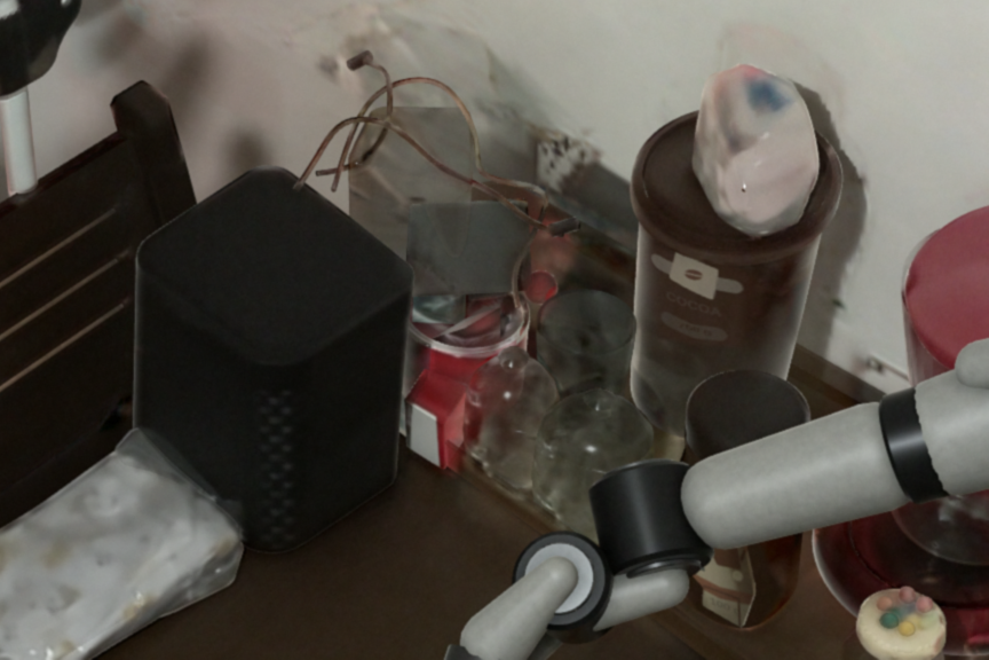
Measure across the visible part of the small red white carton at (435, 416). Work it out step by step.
Real span ≈ 6.4 cm
Opposite edges: (414, 451), (457, 382)
Span in the image = sqrt((457 - 414)^2 + (451 - 382)^2) = 81 px
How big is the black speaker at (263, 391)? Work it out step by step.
Real span ≈ 28.2 cm
Opposite edges: (249, 548), (284, 168)
Span in the image = sqrt((284 - 249)^2 + (548 - 168)^2) = 382 px
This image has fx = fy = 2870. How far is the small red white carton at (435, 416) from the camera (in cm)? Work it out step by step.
Distance = focal length * real span / span in the image = 2870 * 6.4 / 81 = 226.8 cm
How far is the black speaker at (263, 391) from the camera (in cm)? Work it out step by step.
Distance = focal length * real span / span in the image = 2870 * 28.2 / 382 = 211.9 cm
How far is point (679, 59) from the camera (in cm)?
224.8
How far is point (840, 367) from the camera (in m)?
2.29
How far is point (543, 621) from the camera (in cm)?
163.0
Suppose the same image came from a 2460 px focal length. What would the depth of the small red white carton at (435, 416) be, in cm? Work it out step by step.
Distance = focal length * real span / span in the image = 2460 * 6.4 / 81 = 194.4 cm
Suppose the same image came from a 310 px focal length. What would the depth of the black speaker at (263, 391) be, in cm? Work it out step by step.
Distance = focal length * real span / span in the image = 310 * 28.2 / 382 = 22.9 cm
